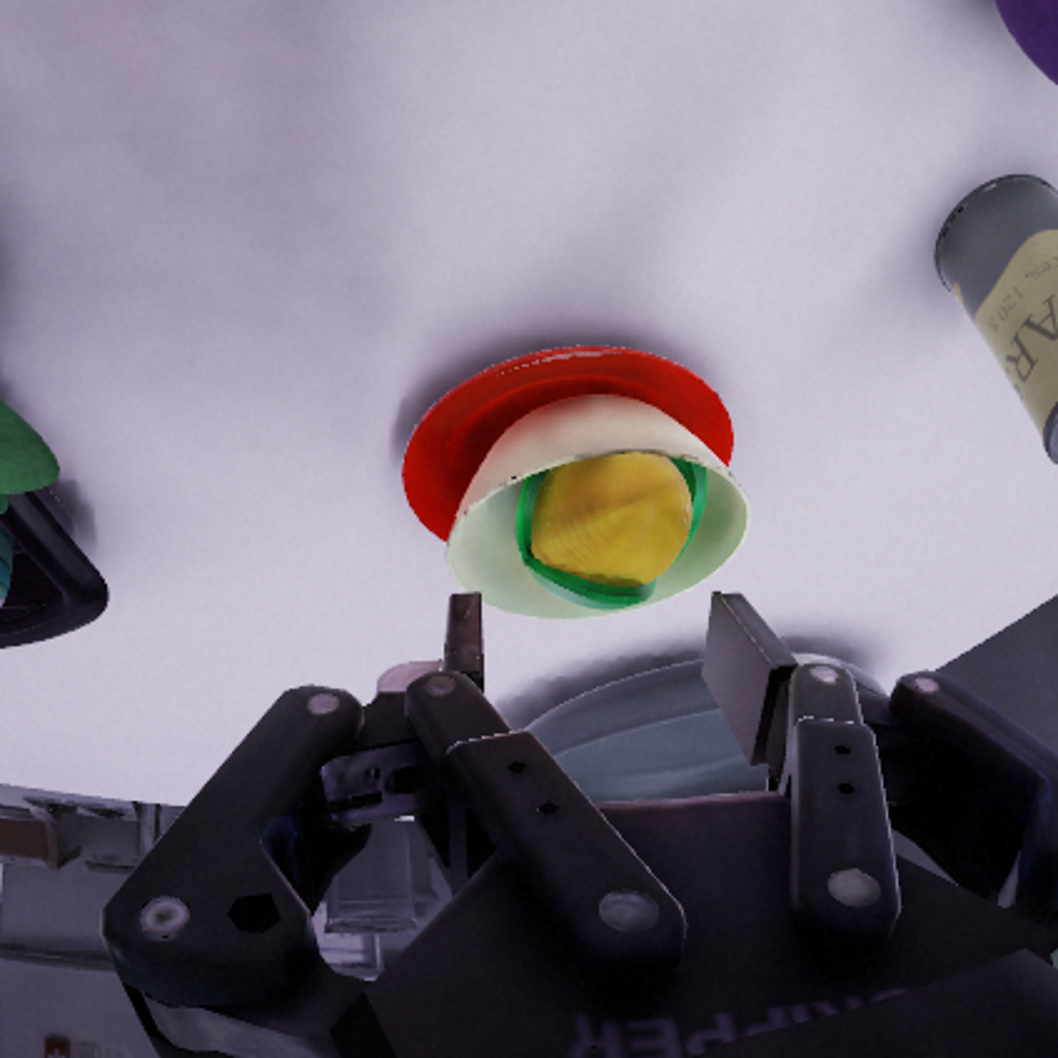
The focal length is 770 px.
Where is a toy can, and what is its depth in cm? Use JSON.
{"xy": [1034, 308], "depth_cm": 13.7}
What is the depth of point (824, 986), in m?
0.066
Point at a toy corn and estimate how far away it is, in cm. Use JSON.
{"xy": [607, 532], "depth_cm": 16.7}
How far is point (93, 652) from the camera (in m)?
0.323
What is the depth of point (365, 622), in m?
0.317
